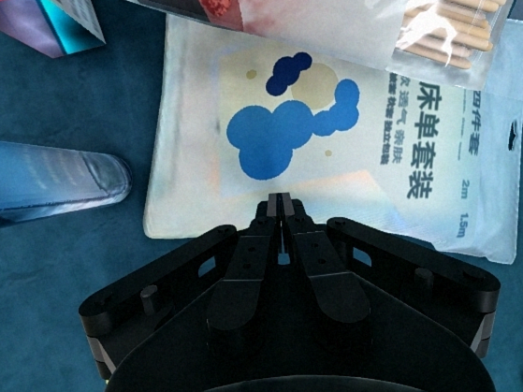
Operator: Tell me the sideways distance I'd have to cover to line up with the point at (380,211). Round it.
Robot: right by 8 centimetres
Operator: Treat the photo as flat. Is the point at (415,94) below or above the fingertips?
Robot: above
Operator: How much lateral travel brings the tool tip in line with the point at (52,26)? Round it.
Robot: left by 17 centimetres
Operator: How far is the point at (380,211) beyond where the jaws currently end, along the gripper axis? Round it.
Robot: 3 centimetres
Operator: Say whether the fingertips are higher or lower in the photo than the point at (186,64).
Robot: lower
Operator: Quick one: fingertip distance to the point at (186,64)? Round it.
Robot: 13 centimetres
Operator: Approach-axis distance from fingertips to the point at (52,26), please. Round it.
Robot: 6 centimetres
